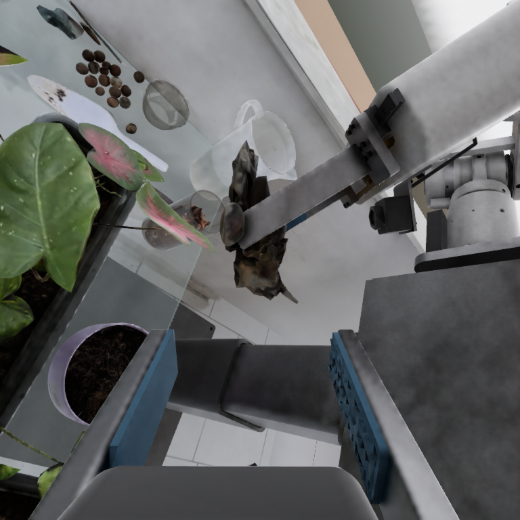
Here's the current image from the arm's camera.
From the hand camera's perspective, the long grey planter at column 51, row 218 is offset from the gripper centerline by two centimetres up.
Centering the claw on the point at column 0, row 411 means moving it twenty-eight centimetres to the left and twenty centimetres down.
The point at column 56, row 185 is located twenty-five centimetres from the end effector's fingertips.
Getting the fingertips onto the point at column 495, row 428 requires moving twenty-two centimetres to the right, seventeen centimetres down and thirteen centimetres forward.
